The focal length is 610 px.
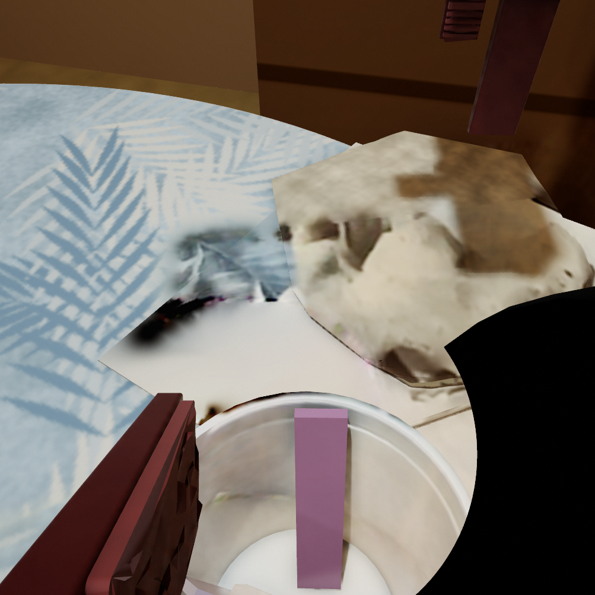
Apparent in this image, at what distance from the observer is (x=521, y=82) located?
10.75 inches

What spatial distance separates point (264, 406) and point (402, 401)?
0.150 m

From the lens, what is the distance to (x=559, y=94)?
90.8 cm

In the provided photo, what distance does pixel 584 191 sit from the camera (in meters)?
1.020

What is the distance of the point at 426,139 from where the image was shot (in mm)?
520

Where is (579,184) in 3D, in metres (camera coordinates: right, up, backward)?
(0.467, 0.187, -1.012)

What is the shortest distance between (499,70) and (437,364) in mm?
166

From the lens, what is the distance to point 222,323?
400 mm

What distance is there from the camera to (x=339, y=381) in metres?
0.369

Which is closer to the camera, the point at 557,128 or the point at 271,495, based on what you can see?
the point at 271,495

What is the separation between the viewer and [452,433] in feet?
1.135

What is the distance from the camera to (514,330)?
0.058 ft

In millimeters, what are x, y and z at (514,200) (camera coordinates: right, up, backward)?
(164, 73, -461)

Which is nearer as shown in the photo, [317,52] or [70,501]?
[70,501]

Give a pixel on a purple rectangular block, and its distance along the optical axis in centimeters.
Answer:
(323, 550), 26.2 centimeters

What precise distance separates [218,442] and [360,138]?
2.914 feet

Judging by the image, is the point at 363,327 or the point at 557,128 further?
the point at 557,128

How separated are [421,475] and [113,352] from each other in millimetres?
230
